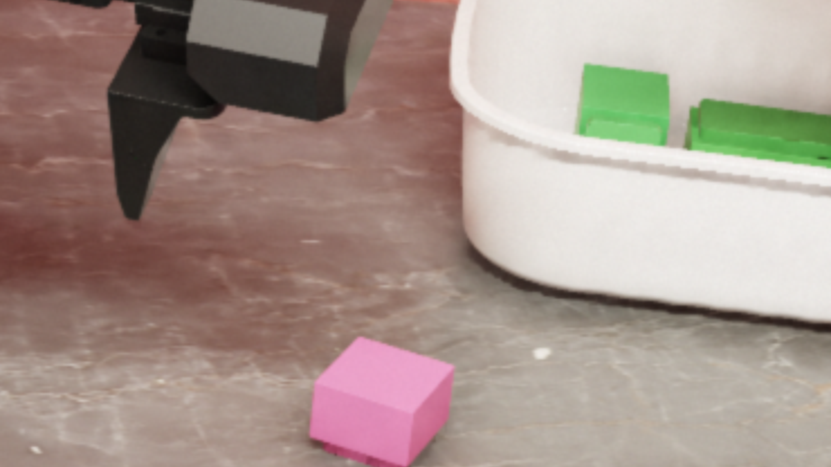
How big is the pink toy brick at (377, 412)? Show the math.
Actual size ≈ 3.7 cm
Opposite edges: (362, 462), (398, 348)
Apparent size = √((398 - 362)² + (462 - 348)²) = 120 px
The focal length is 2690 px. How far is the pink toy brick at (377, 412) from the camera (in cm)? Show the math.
Depth = focal length · actual size / apparent size = 2690 · 3.7 / 120 = 82.9 cm
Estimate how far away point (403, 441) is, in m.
0.788
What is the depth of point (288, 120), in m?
0.991
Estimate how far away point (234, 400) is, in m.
0.818
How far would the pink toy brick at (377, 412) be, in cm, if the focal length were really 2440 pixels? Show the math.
Depth = focal length · actual size / apparent size = 2440 · 3.7 / 120 = 75.2 cm
